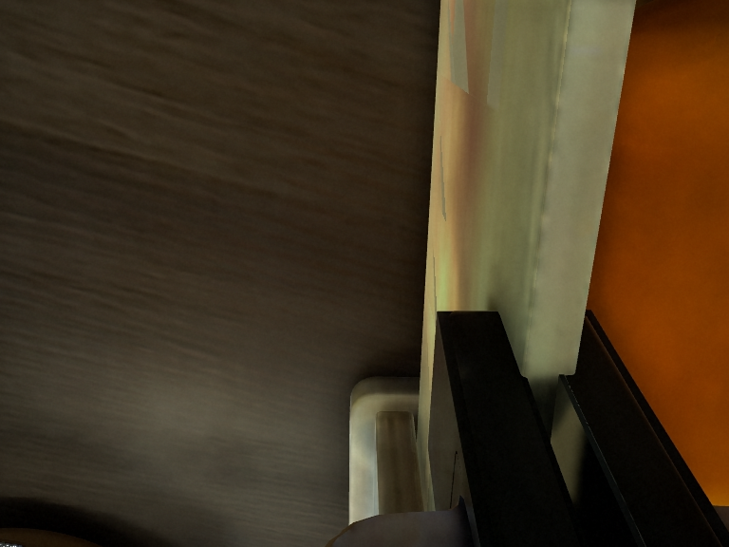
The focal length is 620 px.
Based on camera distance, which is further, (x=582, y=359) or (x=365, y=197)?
(x=365, y=197)

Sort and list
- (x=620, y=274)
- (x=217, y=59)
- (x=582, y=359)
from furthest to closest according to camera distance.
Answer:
(x=217, y=59) → (x=620, y=274) → (x=582, y=359)

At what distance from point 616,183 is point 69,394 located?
6.34 inches

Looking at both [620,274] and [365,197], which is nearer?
[620,274]

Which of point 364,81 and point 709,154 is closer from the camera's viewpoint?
point 709,154

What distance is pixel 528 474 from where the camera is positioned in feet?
0.159

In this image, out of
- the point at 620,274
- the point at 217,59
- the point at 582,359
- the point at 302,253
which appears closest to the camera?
the point at 582,359

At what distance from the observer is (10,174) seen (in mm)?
150

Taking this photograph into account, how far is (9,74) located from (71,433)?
0.104 meters

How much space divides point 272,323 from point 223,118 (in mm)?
56

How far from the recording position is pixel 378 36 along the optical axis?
5.34 inches

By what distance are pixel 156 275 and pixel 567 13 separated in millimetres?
136

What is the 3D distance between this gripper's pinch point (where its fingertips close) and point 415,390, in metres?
0.095

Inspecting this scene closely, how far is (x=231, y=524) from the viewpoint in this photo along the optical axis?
20.2 cm

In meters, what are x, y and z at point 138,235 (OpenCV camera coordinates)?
(-0.057, -0.010, 0.157)

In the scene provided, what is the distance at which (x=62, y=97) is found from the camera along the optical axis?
142 mm

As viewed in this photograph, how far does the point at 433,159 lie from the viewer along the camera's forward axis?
0.137 metres

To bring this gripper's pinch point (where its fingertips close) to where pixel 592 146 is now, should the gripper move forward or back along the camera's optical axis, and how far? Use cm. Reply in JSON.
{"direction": "back", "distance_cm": 2.5}

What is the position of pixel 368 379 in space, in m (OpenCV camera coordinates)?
(0.001, 0.030, 0.174)

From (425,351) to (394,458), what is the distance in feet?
0.093

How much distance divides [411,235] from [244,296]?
0.155 feet

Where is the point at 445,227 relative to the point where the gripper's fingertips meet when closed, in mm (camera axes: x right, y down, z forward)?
(-2, -21, 39)

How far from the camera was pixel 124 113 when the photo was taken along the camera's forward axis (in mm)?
143

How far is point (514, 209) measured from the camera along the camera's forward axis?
6.3 cm

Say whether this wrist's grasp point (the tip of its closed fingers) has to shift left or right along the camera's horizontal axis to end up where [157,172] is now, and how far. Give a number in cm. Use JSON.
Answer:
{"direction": "left", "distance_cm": 6.7}

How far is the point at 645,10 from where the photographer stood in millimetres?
91

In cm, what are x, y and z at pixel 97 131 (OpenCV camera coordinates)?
(-6.3, -3.3, 14.5)
